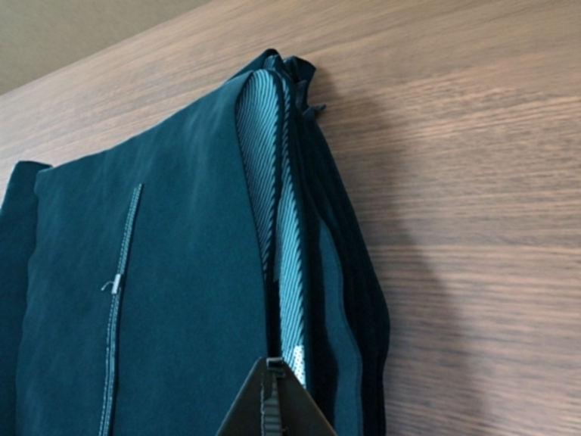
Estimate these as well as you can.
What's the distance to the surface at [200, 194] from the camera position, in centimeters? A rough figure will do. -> 23cm
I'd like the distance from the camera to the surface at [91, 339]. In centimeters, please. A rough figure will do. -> 25cm
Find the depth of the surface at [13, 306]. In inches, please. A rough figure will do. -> 11in
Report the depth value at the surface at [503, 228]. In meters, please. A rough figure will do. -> 0.20m
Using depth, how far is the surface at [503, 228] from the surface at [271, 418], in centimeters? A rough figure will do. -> 16cm
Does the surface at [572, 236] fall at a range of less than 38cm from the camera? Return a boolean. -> true
